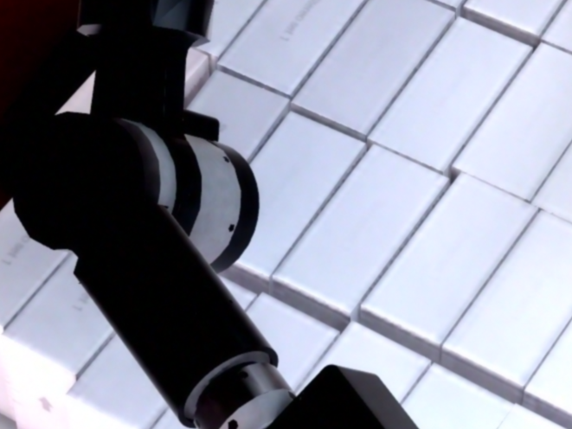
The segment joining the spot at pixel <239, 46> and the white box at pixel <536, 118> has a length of 168 mm.
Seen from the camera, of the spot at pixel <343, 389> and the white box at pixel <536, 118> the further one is the white box at pixel <536, 118>.
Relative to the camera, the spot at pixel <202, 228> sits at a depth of 1170 mm.
